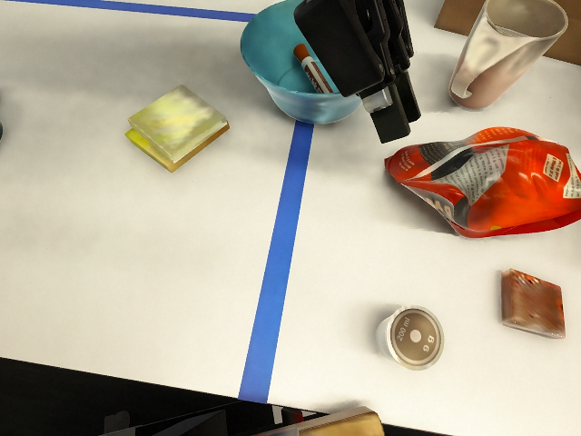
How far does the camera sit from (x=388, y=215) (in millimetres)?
311

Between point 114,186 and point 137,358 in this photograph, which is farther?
point 114,186

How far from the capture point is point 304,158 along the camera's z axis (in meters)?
0.35

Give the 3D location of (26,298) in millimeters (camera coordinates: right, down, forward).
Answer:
(-246, 75, 280)

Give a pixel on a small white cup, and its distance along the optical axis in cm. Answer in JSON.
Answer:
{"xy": [406, 333], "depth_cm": 21.6}

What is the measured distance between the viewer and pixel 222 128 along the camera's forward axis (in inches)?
14.14

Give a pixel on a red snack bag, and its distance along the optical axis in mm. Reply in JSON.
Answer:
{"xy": [536, 190], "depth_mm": 236}

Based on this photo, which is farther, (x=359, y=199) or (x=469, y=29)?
(x=469, y=29)

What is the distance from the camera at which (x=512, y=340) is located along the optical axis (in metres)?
0.26

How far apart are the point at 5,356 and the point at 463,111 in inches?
21.52

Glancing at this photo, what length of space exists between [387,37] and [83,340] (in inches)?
13.29

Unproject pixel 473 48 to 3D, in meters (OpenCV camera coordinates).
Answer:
(0.188, -0.173, 0.298)

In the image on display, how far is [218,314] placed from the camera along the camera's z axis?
0.27 meters

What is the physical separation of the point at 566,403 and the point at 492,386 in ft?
0.19

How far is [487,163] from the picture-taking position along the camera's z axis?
24.9cm

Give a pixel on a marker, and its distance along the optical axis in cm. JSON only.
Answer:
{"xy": [320, 81], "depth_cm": 36.6}

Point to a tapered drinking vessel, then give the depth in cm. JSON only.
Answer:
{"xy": [493, 73], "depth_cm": 31.9}

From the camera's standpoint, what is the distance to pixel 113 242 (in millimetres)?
303

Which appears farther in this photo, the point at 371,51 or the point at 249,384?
the point at 249,384

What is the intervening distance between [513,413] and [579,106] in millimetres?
389

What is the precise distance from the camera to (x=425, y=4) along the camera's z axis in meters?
0.48

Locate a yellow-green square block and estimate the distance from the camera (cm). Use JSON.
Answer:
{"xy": [156, 154], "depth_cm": 33.5}
